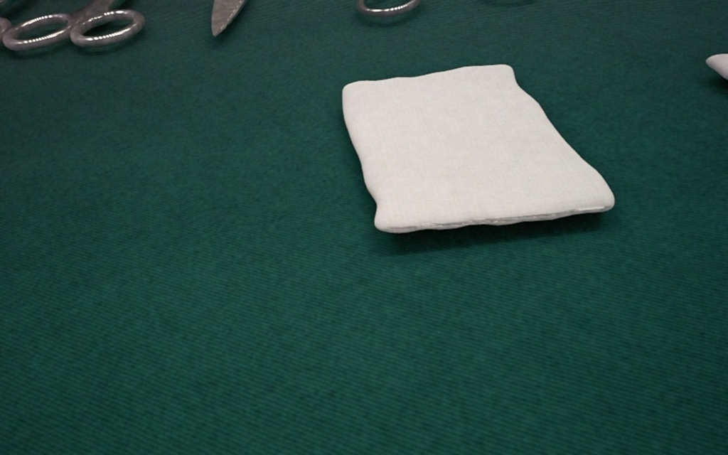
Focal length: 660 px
From the camera's viewpoint, the closer of the white gauze at (x=456, y=138) and point (x=38, y=52) is the white gauze at (x=456, y=138).
Comparing how far point (x=313, y=447) and point (x=553, y=25) are from the camera, the farther is point (x=553, y=25).
The silver surgical instrument at (x=84, y=18) appears at a camera distance of 25.8 centimetres.
Between point (x=104, y=50) and point (x=393, y=435), the lens is nearest to point (x=393, y=435).
The vector from point (x=313, y=447) to the silver surgical instrument at (x=84, y=18) has a length of 21.8 centimetres.
